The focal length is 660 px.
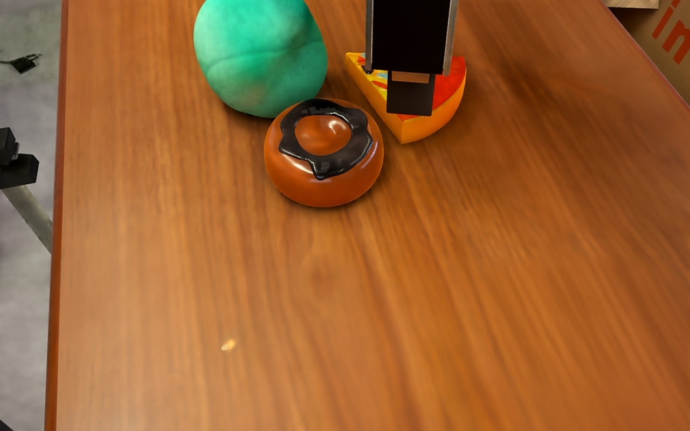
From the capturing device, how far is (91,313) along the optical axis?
295 millimetres

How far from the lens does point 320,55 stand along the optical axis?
354mm

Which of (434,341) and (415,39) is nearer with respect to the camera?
(415,39)

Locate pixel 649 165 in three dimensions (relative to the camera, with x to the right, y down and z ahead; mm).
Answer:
(157, -26, 341)

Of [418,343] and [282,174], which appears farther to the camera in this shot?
[282,174]

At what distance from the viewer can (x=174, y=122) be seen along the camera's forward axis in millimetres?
369

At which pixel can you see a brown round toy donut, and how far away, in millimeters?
(304, 147), 320 millimeters

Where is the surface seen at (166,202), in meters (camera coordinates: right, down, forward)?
(-0.090, -0.006, 0.334)

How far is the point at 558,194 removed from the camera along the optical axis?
0.33 m

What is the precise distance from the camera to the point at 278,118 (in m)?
0.33

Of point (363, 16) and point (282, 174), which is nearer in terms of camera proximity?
point (282, 174)

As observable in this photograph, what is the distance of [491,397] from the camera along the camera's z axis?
267mm

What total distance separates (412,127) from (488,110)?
5.2 cm

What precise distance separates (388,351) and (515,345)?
0.05 metres

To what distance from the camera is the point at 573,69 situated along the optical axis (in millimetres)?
389

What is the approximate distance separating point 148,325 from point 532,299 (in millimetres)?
170

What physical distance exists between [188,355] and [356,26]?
0.24 meters

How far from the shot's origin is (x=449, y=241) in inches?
12.41
